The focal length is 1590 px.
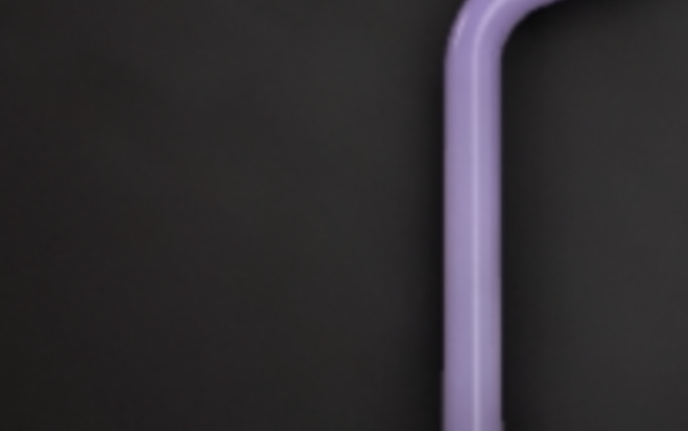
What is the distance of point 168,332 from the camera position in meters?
0.211

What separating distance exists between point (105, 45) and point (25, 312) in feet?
0.124

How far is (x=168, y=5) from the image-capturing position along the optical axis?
0.221m

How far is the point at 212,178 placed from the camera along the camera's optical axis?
0.215 m

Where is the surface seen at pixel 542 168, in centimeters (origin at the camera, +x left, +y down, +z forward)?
(-2.7, -0.6, 21.1)

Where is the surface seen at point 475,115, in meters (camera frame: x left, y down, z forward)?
(-0.017, -0.013, 0.206)

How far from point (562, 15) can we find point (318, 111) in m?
0.036

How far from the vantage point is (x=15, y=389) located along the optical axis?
0.211 metres

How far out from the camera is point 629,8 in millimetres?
215

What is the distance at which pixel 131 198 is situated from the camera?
215 mm

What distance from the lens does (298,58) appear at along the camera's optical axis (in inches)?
8.58

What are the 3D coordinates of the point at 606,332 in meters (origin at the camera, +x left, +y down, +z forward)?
(-0.034, 0.015, 0.206)

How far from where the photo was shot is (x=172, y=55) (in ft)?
0.720

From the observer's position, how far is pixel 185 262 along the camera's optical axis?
21.3 cm
